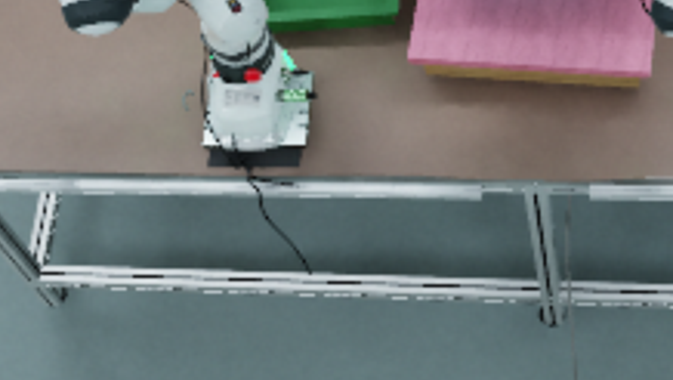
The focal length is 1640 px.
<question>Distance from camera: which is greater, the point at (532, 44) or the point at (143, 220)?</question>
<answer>The point at (143, 220)</answer>
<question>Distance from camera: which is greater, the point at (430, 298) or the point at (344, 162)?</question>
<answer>The point at (430, 298)</answer>
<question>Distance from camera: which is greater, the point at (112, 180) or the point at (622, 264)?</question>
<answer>The point at (622, 264)</answer>
